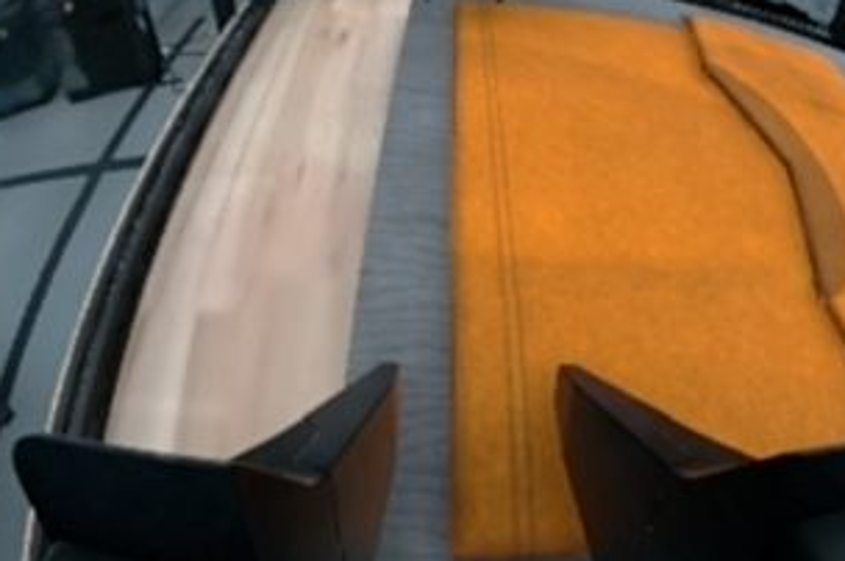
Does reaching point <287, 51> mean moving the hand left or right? left
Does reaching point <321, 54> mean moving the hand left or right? left
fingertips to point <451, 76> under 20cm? yep
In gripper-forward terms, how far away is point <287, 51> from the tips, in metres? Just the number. 0.321
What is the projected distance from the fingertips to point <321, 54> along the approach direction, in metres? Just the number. 0.315
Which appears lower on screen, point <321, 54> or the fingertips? the fingertips
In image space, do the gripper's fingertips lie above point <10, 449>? yep
